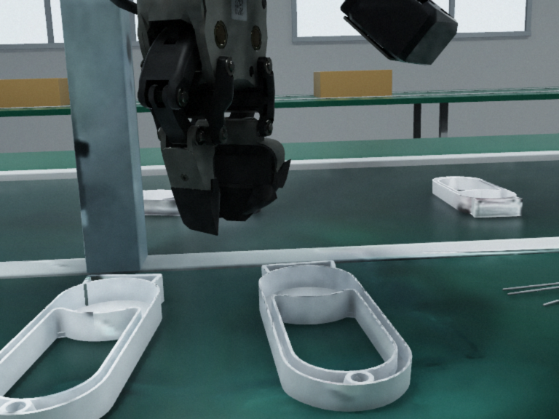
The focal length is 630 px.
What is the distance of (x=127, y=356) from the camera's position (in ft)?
1.019

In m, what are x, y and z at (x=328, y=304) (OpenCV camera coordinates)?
(0.029, 0.056, 0.372)

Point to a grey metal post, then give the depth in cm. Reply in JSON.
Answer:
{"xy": [113, 130], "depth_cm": 45.8}

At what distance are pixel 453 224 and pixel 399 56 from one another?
1.305 ft

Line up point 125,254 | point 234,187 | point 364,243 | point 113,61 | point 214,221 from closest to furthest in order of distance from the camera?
point 214,221
point 234,187
point 113,61
point 125,254
point 364,243

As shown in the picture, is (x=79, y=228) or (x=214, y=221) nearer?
(x=214, y=221)

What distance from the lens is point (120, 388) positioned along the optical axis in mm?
299

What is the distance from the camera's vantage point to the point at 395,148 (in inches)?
47.69

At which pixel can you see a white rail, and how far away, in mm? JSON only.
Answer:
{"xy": [461, 250], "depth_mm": 507}

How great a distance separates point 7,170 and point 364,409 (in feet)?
3.067

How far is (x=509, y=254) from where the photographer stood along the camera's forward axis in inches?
19.72

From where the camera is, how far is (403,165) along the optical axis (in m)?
1.035

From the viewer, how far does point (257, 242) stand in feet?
1.937

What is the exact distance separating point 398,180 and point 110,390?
67.9 centimetres

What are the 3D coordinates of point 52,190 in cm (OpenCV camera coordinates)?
(-32.2, -2.6, 89.7)

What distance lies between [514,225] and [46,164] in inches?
32.05

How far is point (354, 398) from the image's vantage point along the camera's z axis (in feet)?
0.893

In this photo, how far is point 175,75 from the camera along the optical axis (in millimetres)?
285

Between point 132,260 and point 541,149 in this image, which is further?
point 541,149
